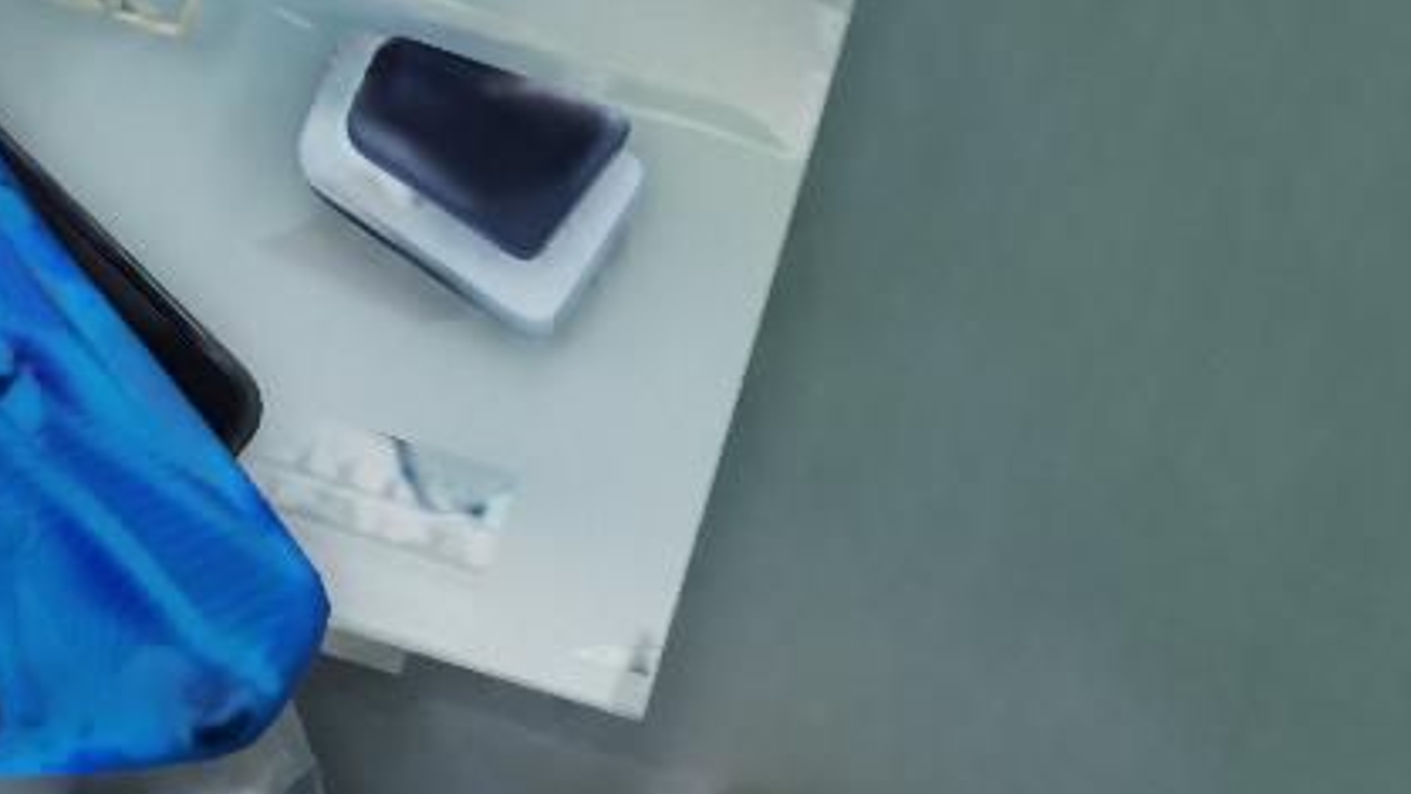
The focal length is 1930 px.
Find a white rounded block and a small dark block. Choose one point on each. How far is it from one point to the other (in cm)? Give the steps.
White rounded block: pixel (437, 244), depth ~ 42.1 cm
Small dark block: pixel (481, 174), depth ~ 41.5 cm
Offset in the image plane ~ 1.8 cm
Depth offset = 42.1 - 41.5 = 0.6 cm
Total distance = sqrt(offset in the image plane**2 + depth offset**2) = sqrt(1.8**2 + 0.6**2) = 1.9 cm
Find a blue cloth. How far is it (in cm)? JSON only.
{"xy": [119, 518], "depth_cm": 39.4}
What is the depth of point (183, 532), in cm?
39.5
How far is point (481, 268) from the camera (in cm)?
42.1
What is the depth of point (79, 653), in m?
0.402
